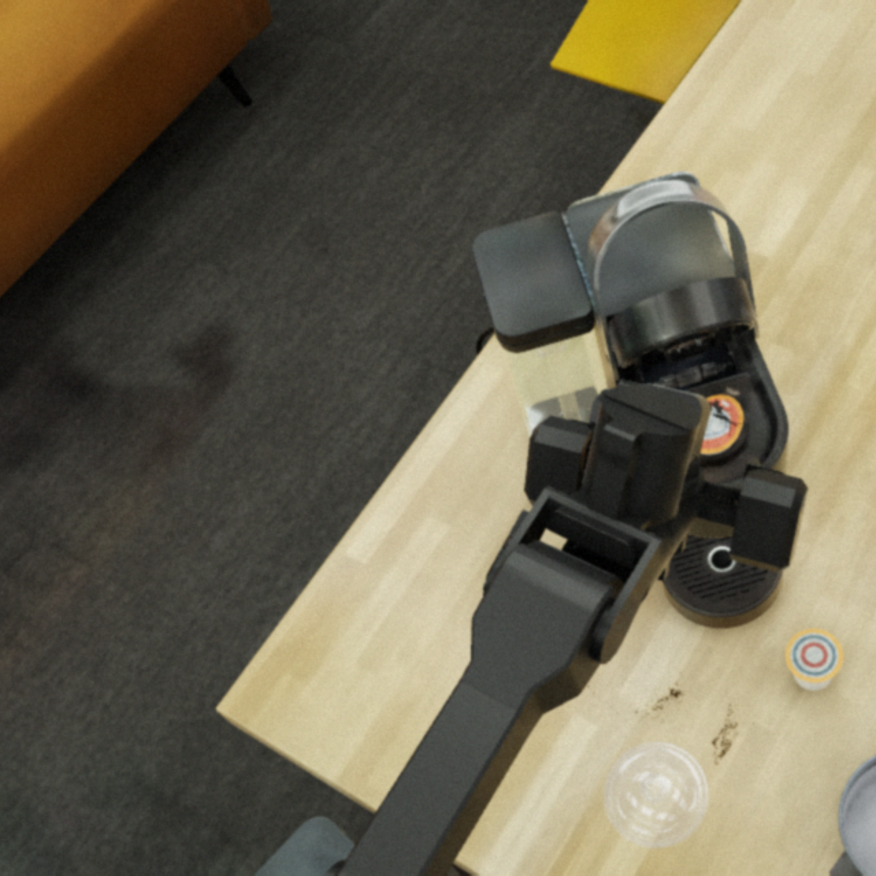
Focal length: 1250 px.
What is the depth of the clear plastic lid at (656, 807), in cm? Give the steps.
Physical size ≈ 9.2 cm
Endpoints: (656, 741), (656, 848)
Size in pixels = 848 - 741 = 107 px
Depth = focal length * physical size / size in pixels = 1250 * 9.2 / 107 = 107.5 cm
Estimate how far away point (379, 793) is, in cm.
113.5
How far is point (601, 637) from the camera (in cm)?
65.9
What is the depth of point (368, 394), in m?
2.23
